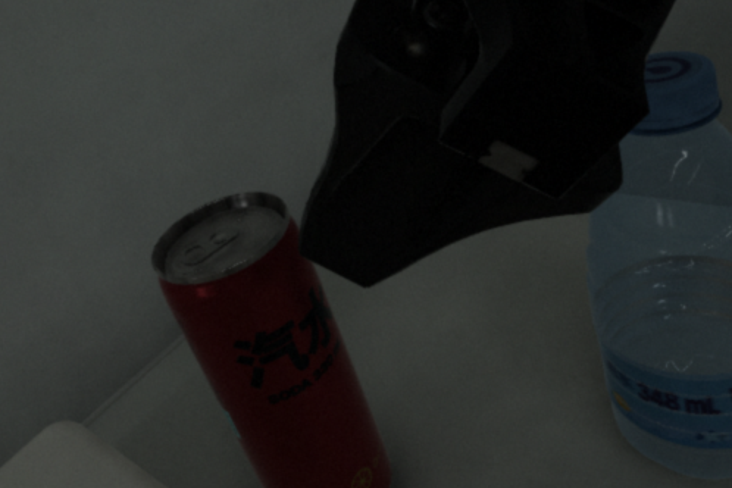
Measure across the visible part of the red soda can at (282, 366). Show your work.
True size ≈ 5.4 cm
Endpoints: (217, 399), (342, 337)
Size in pixels = √((342 - 217)² + (399 - 337)²) = 140 px
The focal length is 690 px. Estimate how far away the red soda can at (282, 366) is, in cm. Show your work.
Distance from the camera = focal length × true size / size in pixels = 690 × 5.4 / 140 = 26.6 cm
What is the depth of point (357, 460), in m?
0.282
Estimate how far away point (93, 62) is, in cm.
40.4
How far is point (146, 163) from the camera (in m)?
0.434
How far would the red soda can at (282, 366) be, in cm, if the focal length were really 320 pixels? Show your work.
Distance from the camera = focal length × true size / size in pixels = 320 × 5.4 / 140 = 12.3 cm
